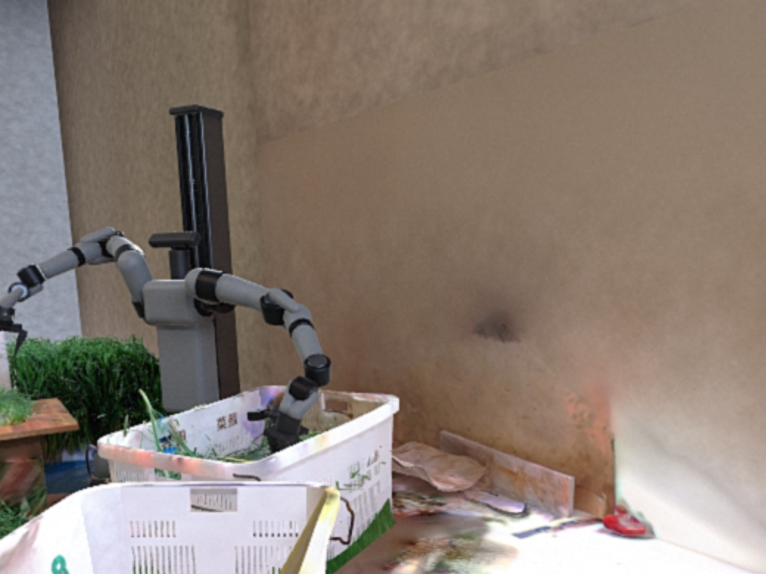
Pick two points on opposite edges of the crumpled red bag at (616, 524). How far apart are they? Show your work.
Physical size ≈ 10.5 cm
Opposite edges: (602, 524), (643, 524)
Size in the image = 643 − 602 = 41 px
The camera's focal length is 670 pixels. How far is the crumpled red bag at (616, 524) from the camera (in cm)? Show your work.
Distance = focal length × physical size / size in the image = 670 × 10.5 / 41 = 171.6 cm
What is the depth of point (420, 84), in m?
2.28
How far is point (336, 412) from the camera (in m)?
1.98
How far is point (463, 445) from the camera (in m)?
2.29
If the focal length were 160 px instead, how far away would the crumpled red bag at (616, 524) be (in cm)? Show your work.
Distance = focal length × physical size / size in the image = 160 × 10.5 / 41 = 41.0 cm
